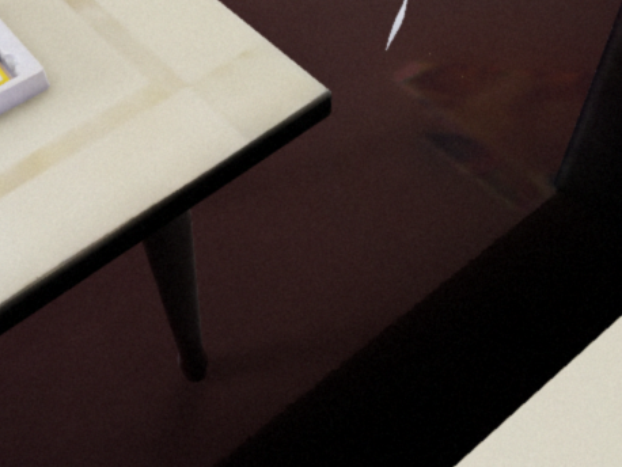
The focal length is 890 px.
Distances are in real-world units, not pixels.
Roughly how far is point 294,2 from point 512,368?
3.559ft

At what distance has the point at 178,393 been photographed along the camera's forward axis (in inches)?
64.40

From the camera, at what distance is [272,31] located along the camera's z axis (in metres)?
2.183

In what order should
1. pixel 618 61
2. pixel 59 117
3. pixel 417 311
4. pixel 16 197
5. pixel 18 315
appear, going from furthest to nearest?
pixel 417 311 > pixel 618 61 > pixel 59 117 > pixel 16 197 > pixel 18 315

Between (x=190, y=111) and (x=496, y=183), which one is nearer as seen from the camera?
(x=190, y=111)

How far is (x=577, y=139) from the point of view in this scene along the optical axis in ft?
5.840

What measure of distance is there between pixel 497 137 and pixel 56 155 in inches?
48.51

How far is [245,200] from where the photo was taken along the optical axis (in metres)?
1.888

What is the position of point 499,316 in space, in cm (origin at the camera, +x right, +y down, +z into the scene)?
(35.4, 15.7, 173.9)

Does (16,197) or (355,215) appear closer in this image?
(16,197)

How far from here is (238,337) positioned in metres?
1.703

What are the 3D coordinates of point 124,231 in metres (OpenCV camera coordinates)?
(-0.196, -0.002, 0.925)

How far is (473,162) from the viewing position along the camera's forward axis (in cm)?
195.4

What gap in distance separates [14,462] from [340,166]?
89.4 cm

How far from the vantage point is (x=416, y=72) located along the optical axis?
210.6 centimetres

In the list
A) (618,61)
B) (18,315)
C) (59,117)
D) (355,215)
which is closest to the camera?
(18,315)

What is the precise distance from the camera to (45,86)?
1.034 m

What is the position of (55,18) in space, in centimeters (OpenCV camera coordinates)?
(-32.7, -27.6, 111.0)

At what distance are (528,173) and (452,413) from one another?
0.584 metres

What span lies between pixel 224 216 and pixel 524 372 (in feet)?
2.173

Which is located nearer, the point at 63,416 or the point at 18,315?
the point at 18,315

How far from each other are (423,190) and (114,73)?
3.215 ft

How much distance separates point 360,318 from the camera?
1.732m
